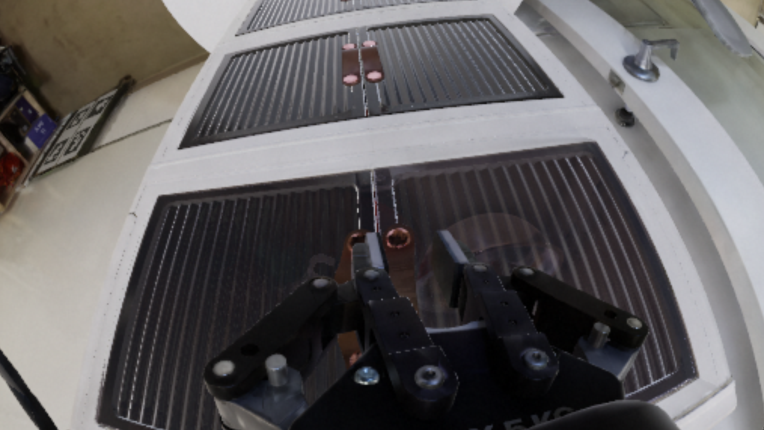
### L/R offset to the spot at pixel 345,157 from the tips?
Left: 1 in

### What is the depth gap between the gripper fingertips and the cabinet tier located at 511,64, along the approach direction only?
8 in

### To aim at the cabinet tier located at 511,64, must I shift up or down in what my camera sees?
Up

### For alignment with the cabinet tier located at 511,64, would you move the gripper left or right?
Right

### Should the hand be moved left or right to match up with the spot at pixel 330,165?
Left

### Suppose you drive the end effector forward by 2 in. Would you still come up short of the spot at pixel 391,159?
Yes

